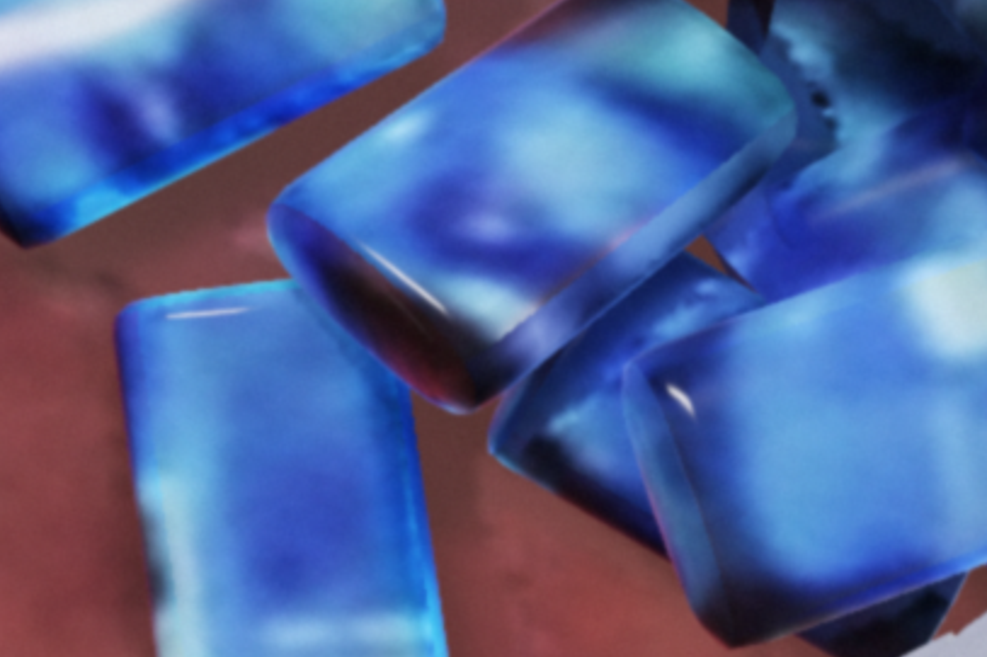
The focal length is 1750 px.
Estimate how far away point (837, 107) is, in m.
0.218
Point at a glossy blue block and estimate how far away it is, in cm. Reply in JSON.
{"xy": [301, 449], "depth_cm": 21.3}
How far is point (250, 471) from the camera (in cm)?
21.1
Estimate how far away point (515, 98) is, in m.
0.212
